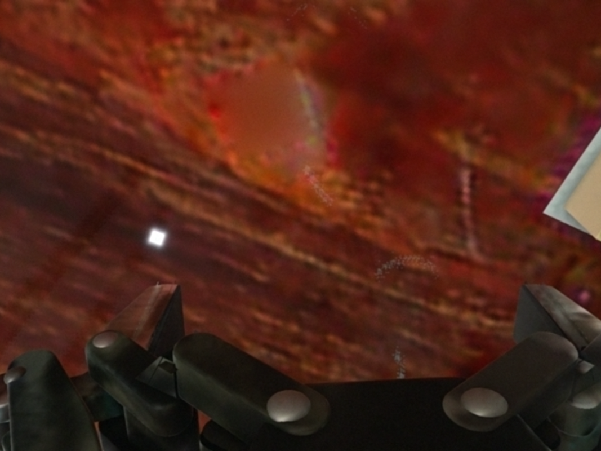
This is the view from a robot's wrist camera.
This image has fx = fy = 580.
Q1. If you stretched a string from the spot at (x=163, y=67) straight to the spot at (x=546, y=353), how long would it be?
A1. I'd say 6.5 inches.

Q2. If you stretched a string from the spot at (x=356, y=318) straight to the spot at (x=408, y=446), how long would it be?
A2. I'd say 6.7 inches.

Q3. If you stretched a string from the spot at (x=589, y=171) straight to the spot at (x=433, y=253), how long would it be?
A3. I'd say 2.7 inches.

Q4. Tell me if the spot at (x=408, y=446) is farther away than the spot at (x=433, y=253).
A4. no

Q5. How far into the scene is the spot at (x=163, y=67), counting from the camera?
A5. I'd say 8.4 inches.

